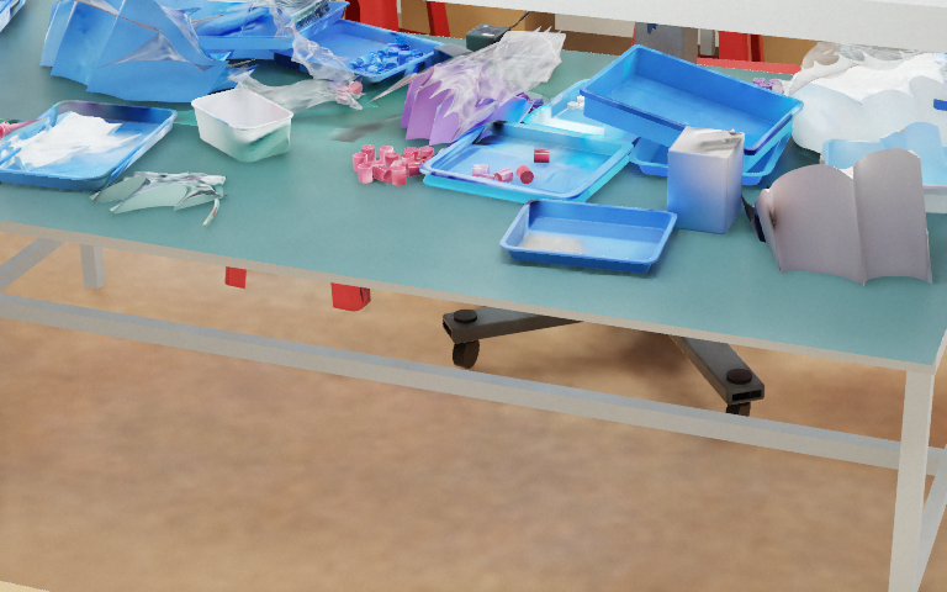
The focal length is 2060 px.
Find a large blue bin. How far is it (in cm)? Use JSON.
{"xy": [660, 102], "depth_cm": 409.8}
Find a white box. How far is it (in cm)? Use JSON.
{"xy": [257, 122], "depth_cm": 419.1}
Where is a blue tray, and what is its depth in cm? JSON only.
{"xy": [96, 170], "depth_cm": 402.8}
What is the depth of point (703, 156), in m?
3.65
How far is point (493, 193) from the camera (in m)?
3.87
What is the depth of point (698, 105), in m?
4.11
